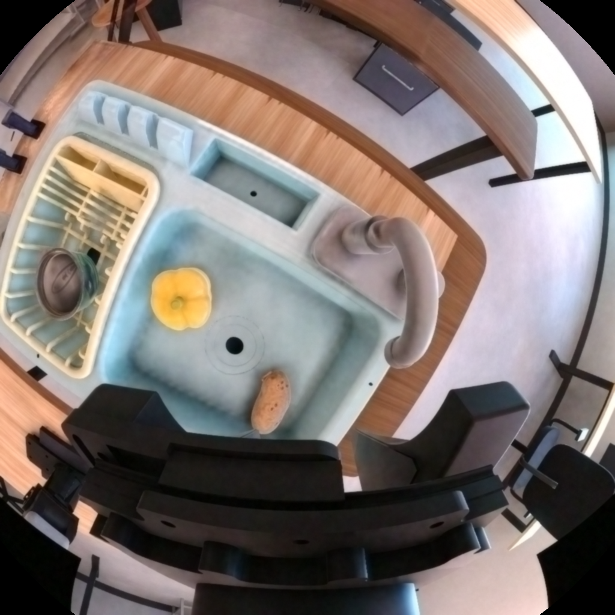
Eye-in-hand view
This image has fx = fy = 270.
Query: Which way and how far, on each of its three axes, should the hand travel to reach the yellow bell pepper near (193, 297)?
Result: Go 8.3 centimeters to the left, 6.6 centimeters up and 6.5 centimeters forward.
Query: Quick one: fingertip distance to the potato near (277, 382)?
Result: Distance is 9.2 centimeters.
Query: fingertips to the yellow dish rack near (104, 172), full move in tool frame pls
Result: Measured from the fingertips in the gripper's own frame, the yellow dish rack near (104, 172) lies 16.7 centimeters to the left, 17.4 centimeters up and 7.9 centimeters forward.
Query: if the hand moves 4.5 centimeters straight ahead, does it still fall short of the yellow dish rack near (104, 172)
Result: yes
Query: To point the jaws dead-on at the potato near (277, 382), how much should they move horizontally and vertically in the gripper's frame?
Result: To line the gripper up with the potato near (277, 382) in its own frame, it should move 2.7 centimeters to the left and 2.5 centimeters down.
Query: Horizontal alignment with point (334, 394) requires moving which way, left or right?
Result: Confirmed: right.
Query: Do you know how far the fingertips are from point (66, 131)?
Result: The fingertips are 31.4 centimeters from point (66, 131).
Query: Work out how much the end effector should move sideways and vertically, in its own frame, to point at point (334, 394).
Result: The alignment correction needed for point (334, 394) in the gripper's frame is 2.7 centimeters to the right and 4.2 centimeters down.
